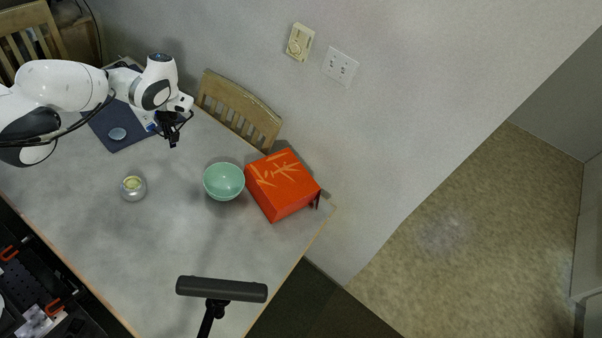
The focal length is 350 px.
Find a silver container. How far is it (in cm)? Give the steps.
Pixel: (133, 185)
Edge pixels: (133, 175), (133, 201)
Span in the image = 201 - 175 = 26 px
True span ~ 9.0 cm
Depth = focal length * true span / span in the image = 350 * 9.0 / 26 = 121.2 cm
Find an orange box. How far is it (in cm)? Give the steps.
Pixel: (293, 190)
Edge pixels: (263, 157), (298, 210)
Span in the image = sqrt((298 - 263)**2 + (210 - 157)**2) = 64 px
True span ~ 23.3 cm
Depth = focal length * true span / span in the image = 350 * 23.3 / 64 = 127.4 cm
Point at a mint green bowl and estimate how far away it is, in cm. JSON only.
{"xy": [225, 183], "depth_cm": 131.0}
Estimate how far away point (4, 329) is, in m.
0.875
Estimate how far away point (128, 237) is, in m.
1.117
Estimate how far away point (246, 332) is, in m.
1.006
